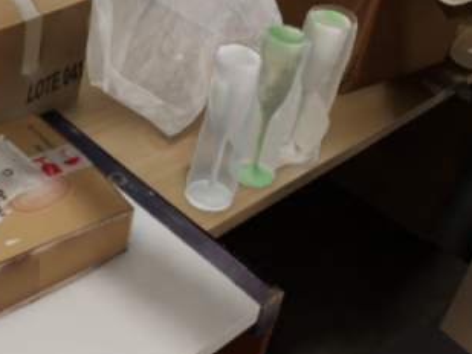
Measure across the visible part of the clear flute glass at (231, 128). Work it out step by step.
True size ≈ 5.7 cm
Edge pixels: (203, 122), (250, 132)
Size in the image = √((250 - 203)² + (132 - 122)²) = 48 px
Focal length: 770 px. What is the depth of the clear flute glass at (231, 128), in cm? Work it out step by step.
Distance = focal length · true size / size in the image = 770 · 5.7 / 48 = 91.4 cm
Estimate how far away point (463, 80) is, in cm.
134.4
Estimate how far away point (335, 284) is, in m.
2.06
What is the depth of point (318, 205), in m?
2.33
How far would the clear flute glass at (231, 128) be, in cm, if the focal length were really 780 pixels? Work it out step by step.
Distance = focal length · true size / size in the image = 780 · 5.7 / 48 = 92.6 cm
